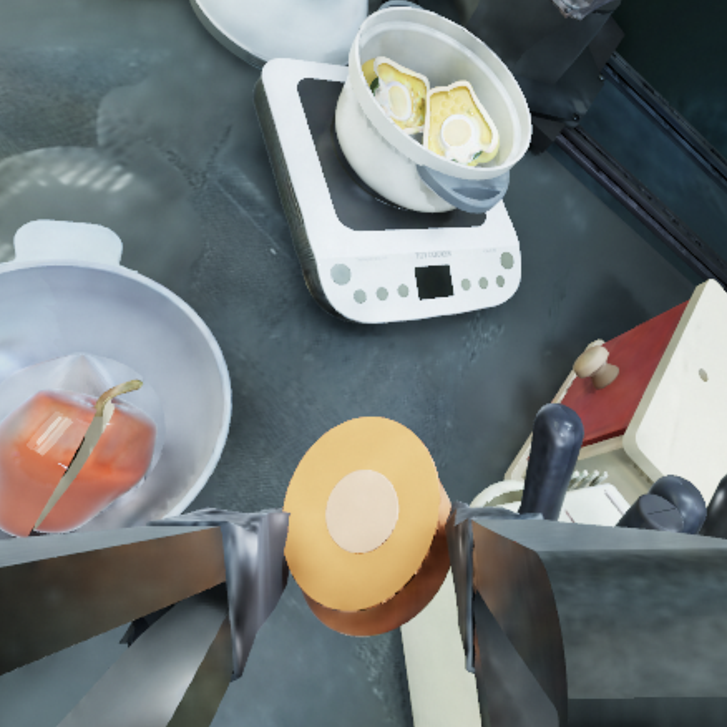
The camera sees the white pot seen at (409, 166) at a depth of 29.3 cm.
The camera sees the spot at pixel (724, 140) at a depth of 55.4 cm.
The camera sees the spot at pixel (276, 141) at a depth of 32.6 cm.
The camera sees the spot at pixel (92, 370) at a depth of 27.3 cm.
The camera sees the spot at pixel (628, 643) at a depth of 3.5 cm.
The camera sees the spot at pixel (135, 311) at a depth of 26.3 cm.
